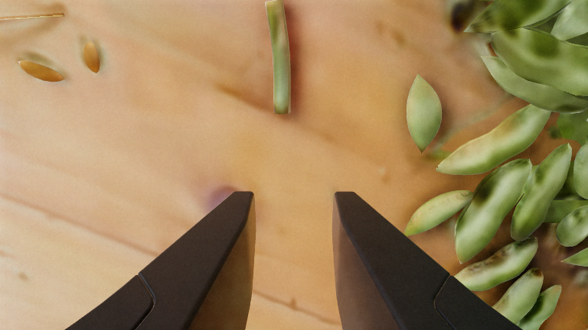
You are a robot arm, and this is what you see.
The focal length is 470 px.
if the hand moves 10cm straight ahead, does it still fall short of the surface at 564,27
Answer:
no
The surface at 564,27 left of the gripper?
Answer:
no
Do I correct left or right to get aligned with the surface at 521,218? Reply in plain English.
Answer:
Right, as far as I can tell.
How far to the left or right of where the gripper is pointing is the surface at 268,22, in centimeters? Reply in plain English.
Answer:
Roughly 0.8cm left for the surface at 268,22.
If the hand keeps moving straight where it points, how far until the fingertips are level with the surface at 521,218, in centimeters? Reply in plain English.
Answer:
5.2cm more.
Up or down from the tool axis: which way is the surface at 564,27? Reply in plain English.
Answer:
It's up in the gripper's frame.
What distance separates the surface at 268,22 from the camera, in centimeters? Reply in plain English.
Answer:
That's 14.2cm.
